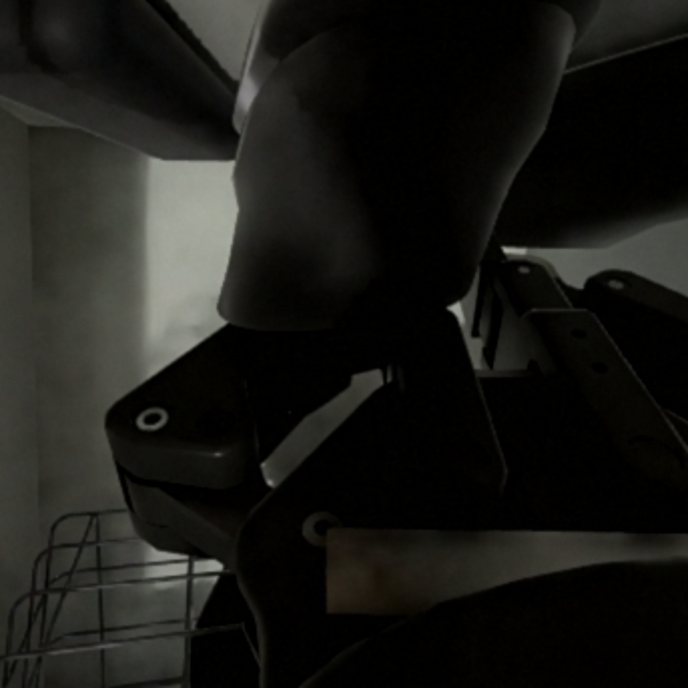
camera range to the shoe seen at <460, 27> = 2.7 inches.
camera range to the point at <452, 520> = 3.0 inches.
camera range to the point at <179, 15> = 6.6 inches.
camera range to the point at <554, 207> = 9.3 inches.
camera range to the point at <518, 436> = 3.5 inches.
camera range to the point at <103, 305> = 14.6 inches.
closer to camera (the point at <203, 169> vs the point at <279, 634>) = The point at <279, 634>.
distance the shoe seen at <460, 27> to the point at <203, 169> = 13.0 inches.
